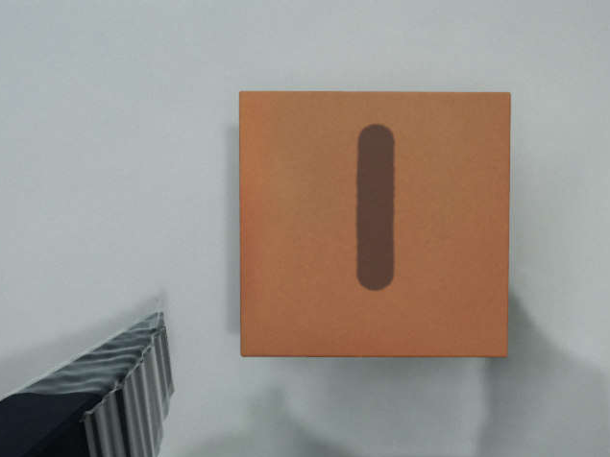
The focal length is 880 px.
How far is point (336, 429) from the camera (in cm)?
21.5
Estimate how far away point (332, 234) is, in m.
0.16
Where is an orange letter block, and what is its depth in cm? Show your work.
Pixel: (421, 276)
Edges: (240, 224), (509, 224)
Size in pixels = 509 - 240 = 269 px
Actual size ≈ 5.0 cm
Distance from the camera = focal length * actual size / size in pixels = 880 * 5.0 / 269 = 16.4 cm
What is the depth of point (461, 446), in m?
0.22
